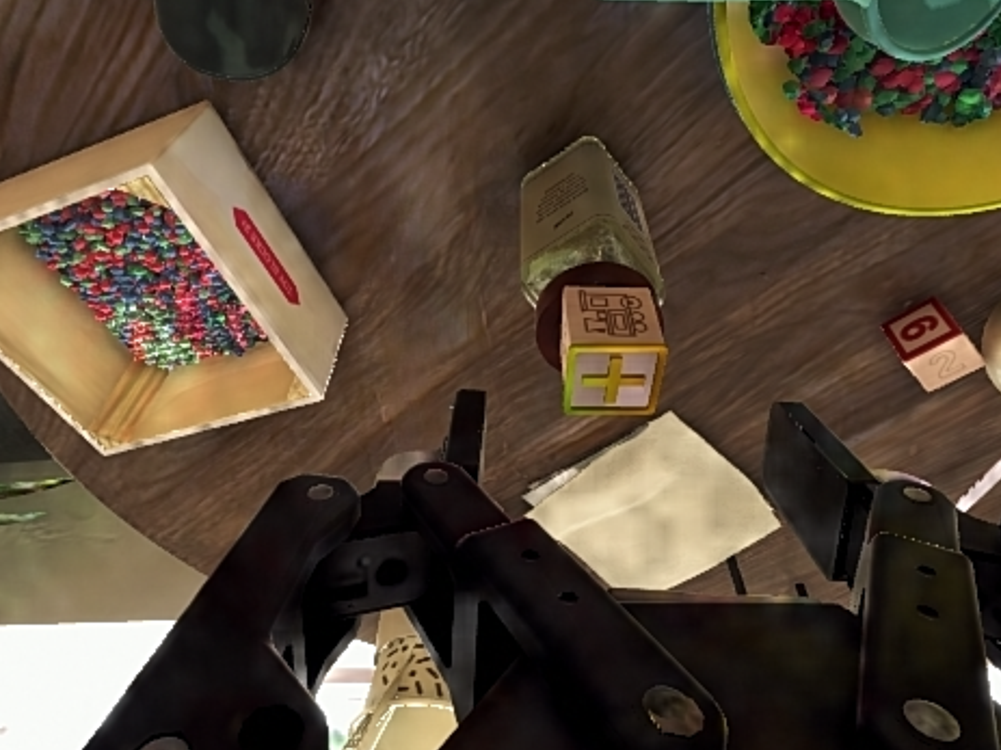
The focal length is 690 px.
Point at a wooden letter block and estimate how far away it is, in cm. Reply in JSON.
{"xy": [615, 325], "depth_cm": 21.0}
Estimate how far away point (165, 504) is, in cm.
48.9
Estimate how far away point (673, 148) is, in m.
0.309
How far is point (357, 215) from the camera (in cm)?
33.6
